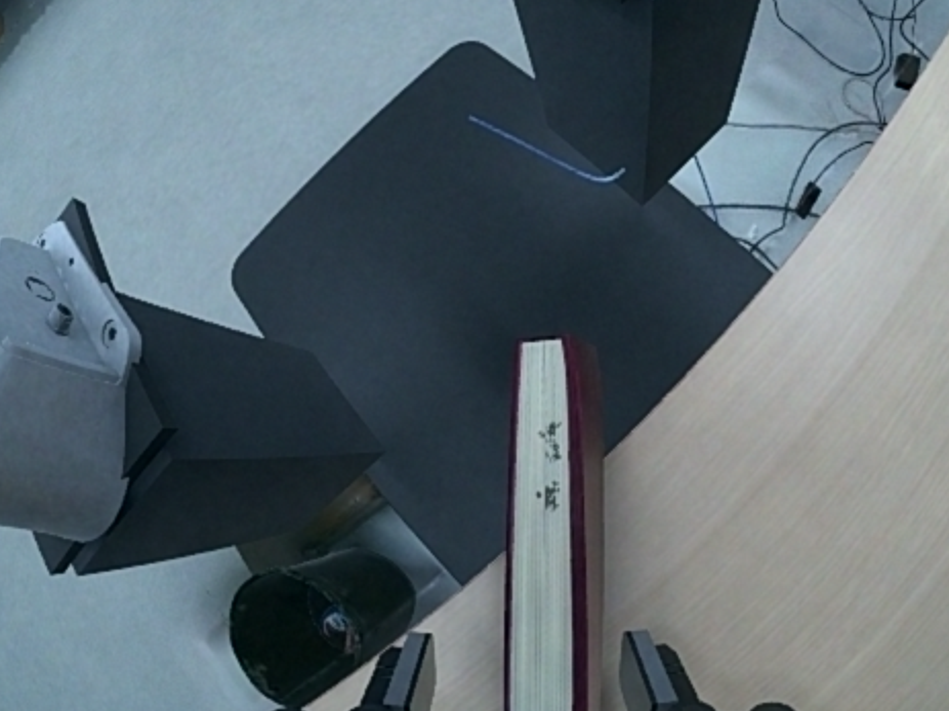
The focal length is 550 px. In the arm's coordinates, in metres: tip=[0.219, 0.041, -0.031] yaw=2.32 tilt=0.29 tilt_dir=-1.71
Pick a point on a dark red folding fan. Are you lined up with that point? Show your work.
Dark red folding fan: pixel (560, 697)
Where the gripper would land: (546, 620)
Gap right in the image ≈ 0.006 m
Gap up in the image ≈ -0.035 m
Image right, in the arm's axes = (cos(yaw), sin(yaw)) = (cos(2.32), sin(2.32)) = (-0.681, 0.732)
Image up, in the arm's axes = (-sin(yaw), cos(yaw)) = (-0.732, -0.681)
Move = gap right × image right + gap up × image up = 0.006 × (-0.681, 0.732) + (-0.035) × (-0.732, -0.681) = (0.022, 0.028) m
Goal = tip + move = (0.219, 0.041) + (0.022, 0.028) = (0.241, 0.069) m
Length of the move = √(0.022² + 0.028²) = 0.036 m
Lined up (within 0.02 m)? 0.036 ≥ 0.02, so no
